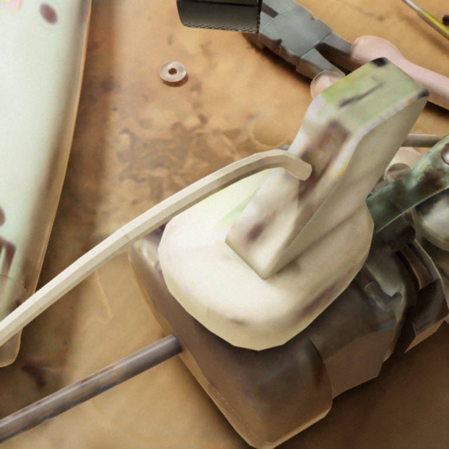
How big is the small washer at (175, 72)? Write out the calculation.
Actual size: about 1.4 cm
Opposite edges: (159, 72), (186, 72)
Size in the image = 186 - 159 = 27 px
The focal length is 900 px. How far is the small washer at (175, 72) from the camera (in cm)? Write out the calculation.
Depth = focal length * actual size / size in the image = 900 * 1.4 / 27 = 46.7 cm
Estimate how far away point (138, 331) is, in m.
0.38
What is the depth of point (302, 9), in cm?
45.7
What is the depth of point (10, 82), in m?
0.40
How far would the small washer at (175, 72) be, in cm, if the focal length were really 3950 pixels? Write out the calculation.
Depth = focal length * actual size / size in the image = 3950 * 1.4 / 27 = 204.8 cm
